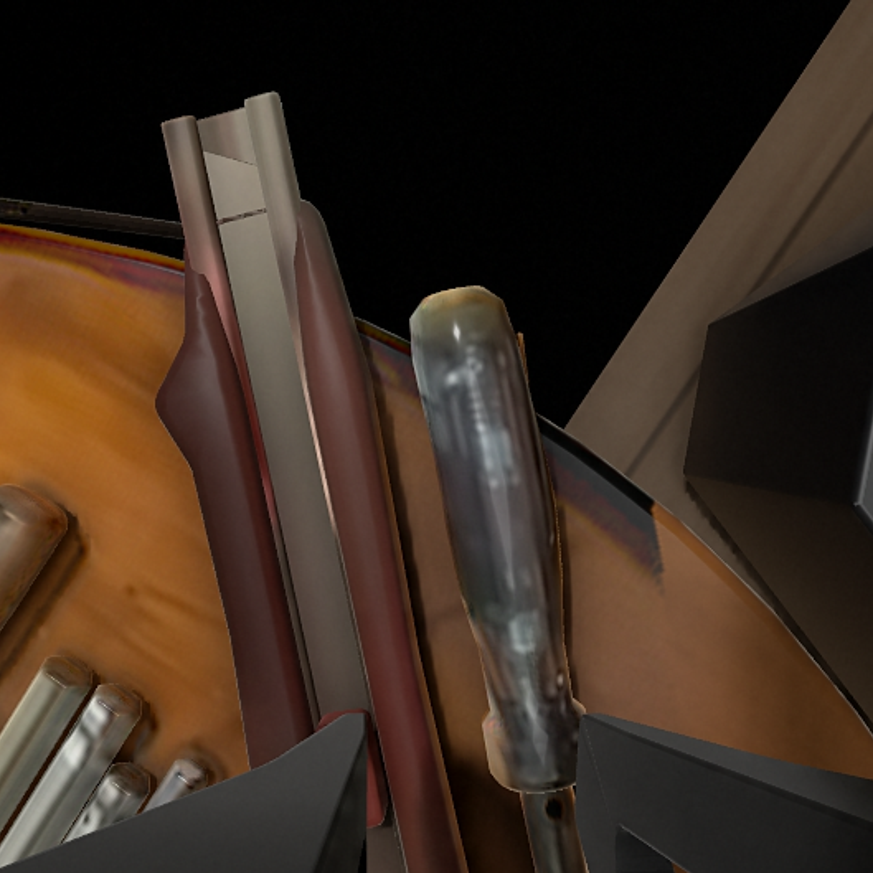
<question>need to line the fingers up with the clear screwdriver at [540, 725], which way, left or right?</question>
<answer>Should be right.</answer>
<question>Along the line the hand is pointing, how far ahead of the fingertips does the red utility knife lie?</question>
<answer>I'd say 4.0 cm.</answer>
<question>I'm trying to aim at the red utility knife — tell me the sideways and up/down shift.</question>
<answer>Move the gripper 2.6 cm to the left and 1.2 cm up.</answer>
<question>Fingertips to pixel [50, 748]: how far?</question>
<answer>Distance is 8.8 cm.</answer>
<question>What's the horizontal offset of pixel [289, 185] from the tool tip in this view?</question>
<answer>My estimate is 2.5 cm to the left.</answer>
